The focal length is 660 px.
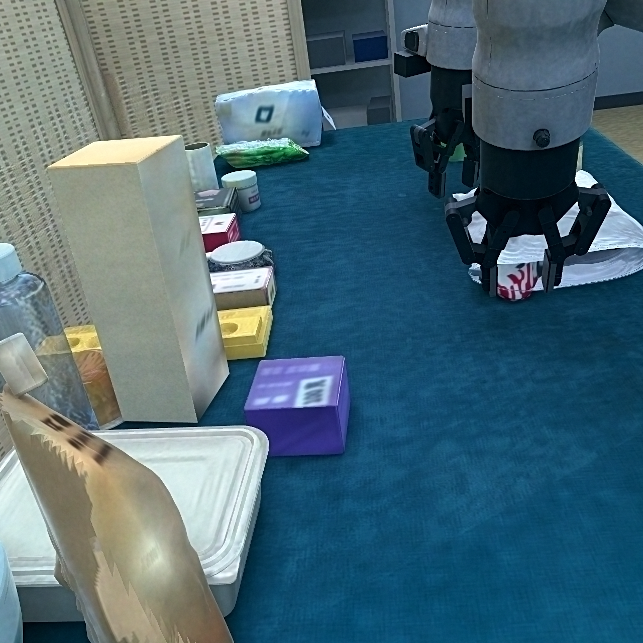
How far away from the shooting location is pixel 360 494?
0.45m

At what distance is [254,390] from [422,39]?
51.2cm

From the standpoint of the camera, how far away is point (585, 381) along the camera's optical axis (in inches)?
20.57

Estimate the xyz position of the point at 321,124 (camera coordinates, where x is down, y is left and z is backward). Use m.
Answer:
(-0.382, 0.000, -1.275)

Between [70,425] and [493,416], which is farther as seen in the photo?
[493,416]

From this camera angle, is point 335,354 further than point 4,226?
No

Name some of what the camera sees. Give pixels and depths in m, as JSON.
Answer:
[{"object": "beige carton", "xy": [150, 205], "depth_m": 0.456}, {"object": "brown pouch", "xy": [121, 542], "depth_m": 0.250}, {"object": "purple box", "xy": [305, 398], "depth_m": 0.475}]

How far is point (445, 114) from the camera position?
2.635ft

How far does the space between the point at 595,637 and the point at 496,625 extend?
48 mm

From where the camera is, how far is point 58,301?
4.662 ft

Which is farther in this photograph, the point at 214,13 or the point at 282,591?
the point at 214,13

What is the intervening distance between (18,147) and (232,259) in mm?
785

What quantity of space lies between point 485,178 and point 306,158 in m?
0.74

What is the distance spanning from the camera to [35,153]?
4.414 ft

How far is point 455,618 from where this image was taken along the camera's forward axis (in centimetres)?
35.5

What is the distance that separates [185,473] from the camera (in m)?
0.40

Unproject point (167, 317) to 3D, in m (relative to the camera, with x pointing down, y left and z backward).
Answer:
(-0.003, 0.116, -0.494)

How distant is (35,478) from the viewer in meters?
0.25
